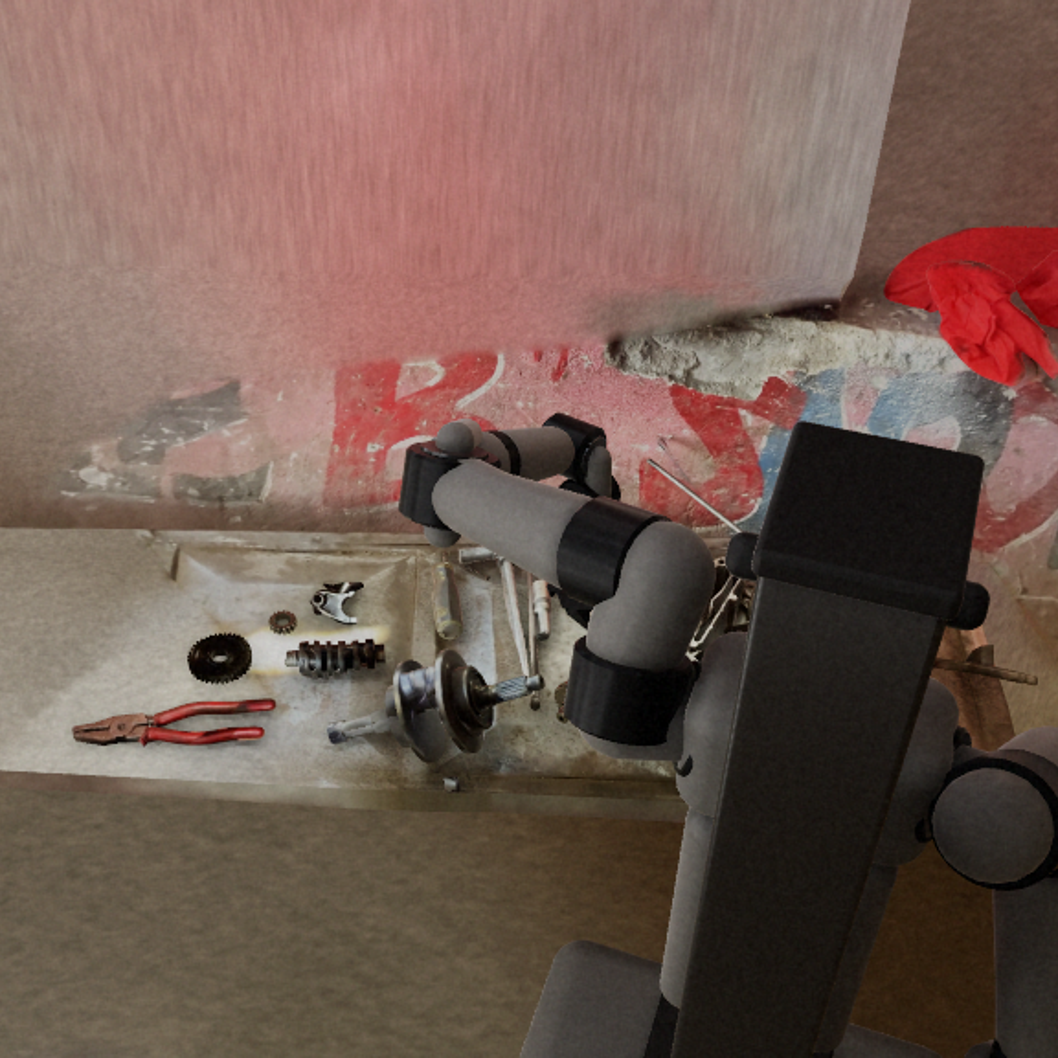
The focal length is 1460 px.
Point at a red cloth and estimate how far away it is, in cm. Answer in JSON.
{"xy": [1031, 256], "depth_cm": 186.8}
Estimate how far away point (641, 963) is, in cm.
176.6
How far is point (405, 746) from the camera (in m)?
1.604
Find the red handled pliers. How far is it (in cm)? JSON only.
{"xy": [122, 730], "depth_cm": 166.4}
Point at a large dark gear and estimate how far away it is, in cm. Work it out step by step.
Location: (210, 645)
Opposite edges: (187, 658), (251, 658)
Apparent size = 251 - 187 = 64 px
True size ≈ 7.6 cm
Distance from the camera = focal length × true size / apparent size = 1460 × 7.6 / 64 = 173.4 cm
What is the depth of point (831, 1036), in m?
1.311
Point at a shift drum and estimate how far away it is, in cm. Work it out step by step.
Location: (355, 651)
Opposite edges: (287, 658), (385, 658)
Apparent size = 385 - 287 = 98 px
True size ≈ 11.5 cm
Distance from the camera = focal length × true size / apparent size = 1460 × 11.5 / 98 = 171.3 cm
